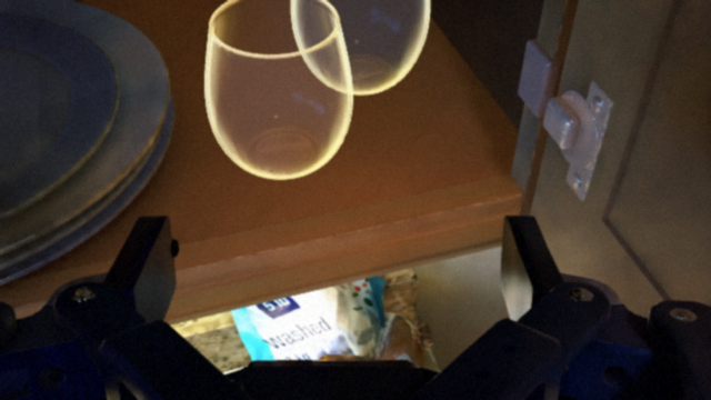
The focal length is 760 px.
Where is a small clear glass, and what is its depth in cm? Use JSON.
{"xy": [276, 75], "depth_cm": 37.8}
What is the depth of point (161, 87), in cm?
44.7
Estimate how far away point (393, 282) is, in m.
0.923
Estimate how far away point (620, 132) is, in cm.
32.6
